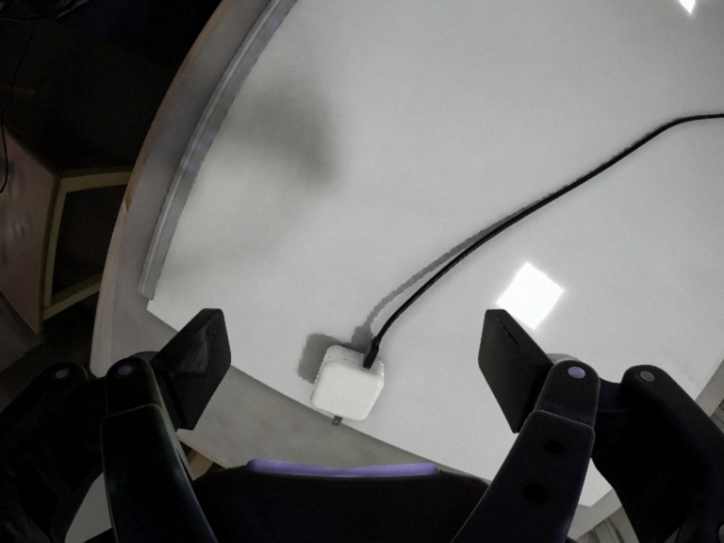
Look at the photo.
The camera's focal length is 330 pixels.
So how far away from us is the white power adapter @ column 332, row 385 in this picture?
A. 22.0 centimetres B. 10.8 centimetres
A.
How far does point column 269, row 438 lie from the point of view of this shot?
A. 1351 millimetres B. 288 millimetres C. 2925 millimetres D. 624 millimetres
B.
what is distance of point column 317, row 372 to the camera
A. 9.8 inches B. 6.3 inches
A.
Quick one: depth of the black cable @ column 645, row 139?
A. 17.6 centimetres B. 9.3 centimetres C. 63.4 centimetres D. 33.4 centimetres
A.
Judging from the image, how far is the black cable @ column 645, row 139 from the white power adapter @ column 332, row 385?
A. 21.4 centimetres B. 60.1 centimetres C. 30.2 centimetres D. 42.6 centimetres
C.
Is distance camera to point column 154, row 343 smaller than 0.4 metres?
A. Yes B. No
A.
